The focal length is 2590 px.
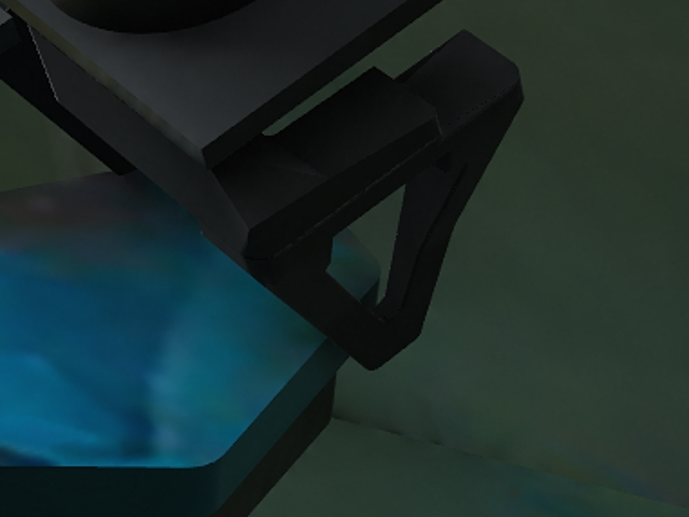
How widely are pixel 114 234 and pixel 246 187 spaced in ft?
0.300

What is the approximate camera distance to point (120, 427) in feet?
1.672

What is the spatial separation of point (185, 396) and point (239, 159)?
0.061 m

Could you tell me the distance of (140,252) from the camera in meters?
0.558

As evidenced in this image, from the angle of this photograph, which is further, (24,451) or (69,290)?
(69,290)

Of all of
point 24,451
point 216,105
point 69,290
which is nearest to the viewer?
point 216,105

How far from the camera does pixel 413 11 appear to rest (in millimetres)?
480

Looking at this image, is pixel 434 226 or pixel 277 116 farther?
pixel 434 226

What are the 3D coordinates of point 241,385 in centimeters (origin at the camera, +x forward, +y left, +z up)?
(52.2, 2.1, -2.6)

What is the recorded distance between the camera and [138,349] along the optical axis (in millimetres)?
530

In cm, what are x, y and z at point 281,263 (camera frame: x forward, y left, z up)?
(48.1, 1.2, -0.1)

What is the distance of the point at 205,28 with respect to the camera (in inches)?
19.02

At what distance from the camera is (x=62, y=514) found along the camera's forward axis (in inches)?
19.93

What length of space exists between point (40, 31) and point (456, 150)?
8.3cm

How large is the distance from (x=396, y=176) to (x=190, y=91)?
0.044m

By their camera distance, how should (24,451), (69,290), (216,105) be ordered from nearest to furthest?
(216,105) < (24,451) < (69,290)

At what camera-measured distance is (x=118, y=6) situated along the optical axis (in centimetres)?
48.1

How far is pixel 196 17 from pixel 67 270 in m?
0.089

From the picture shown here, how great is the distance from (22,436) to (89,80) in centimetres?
7.1

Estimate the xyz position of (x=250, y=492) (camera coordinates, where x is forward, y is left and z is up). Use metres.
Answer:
(0.544, 0.020, -0.049)

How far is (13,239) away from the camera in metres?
0.559

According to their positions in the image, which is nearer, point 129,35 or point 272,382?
point 129,35

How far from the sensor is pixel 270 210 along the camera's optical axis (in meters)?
0.475
